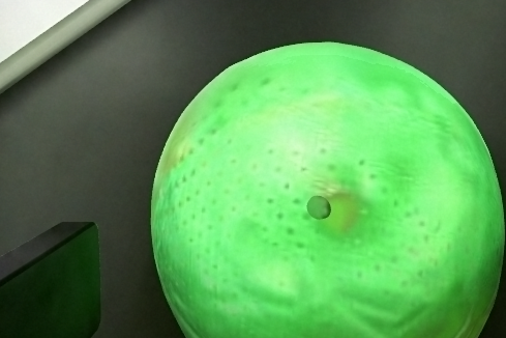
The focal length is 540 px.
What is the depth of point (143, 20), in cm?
17.5
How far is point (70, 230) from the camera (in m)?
0.096
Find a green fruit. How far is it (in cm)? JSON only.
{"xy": [326, 151], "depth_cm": 8.9}
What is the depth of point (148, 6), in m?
0.176
